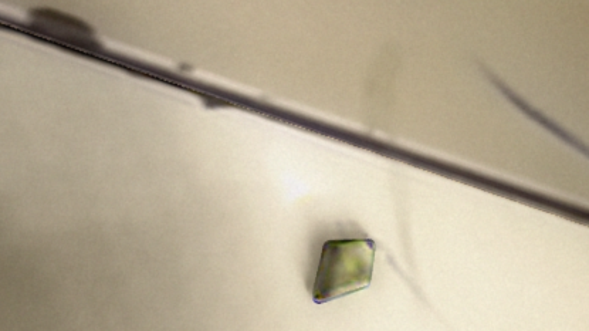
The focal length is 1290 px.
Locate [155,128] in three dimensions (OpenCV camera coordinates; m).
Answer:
(-0.018, -0.005, 0.162)

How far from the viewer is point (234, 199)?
15.9 centimetres

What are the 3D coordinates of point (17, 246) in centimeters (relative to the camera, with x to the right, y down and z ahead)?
(-3.3, 1.0, 15.4)

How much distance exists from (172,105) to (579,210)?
0.05m

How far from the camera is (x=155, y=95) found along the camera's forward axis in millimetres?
165

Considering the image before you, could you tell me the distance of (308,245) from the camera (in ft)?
0.51

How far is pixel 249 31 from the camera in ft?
0.55

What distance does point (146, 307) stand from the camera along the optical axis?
0.15 metres

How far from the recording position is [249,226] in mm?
157

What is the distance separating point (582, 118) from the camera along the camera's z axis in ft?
0.54

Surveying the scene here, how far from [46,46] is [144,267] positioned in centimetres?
3.4

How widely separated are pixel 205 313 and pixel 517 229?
0.04 meters

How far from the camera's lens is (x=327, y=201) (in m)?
0.16

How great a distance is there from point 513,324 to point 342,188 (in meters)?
0.03

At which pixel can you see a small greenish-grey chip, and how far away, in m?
(355, 274), 0.152 m
